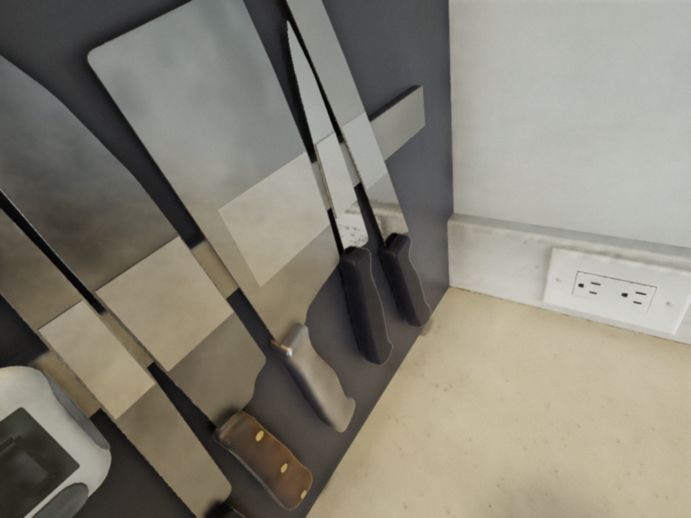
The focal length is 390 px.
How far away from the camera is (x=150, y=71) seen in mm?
143

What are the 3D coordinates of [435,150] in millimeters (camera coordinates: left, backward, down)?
(-91, -397, -109)

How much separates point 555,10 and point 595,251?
22.1cm

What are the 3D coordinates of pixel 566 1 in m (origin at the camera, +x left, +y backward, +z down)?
(-0.173, -0.309, -0.202)

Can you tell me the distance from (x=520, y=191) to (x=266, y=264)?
31.6cm

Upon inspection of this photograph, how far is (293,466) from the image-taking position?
26.3cm

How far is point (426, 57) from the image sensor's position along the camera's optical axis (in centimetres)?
34.0

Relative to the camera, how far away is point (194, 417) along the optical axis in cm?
21.0

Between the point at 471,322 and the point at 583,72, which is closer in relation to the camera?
the point at 583,72

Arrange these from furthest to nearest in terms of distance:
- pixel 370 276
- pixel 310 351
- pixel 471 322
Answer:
1. pixel 471 322
2. pixel 370 276
3. pixel 310 351

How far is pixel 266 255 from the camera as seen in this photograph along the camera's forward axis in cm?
21.3

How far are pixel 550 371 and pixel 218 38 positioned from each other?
0.408 meters

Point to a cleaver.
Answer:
(233,165)

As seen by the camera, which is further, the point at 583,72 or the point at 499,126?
the point at 499,126

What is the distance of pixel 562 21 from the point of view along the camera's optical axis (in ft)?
1.042

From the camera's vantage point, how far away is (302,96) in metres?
0.212

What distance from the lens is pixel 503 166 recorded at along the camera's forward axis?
1.356 ft

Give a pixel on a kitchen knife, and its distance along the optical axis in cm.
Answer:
(311, 27), 20.6 cm

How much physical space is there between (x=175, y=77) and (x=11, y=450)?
136 millimetres
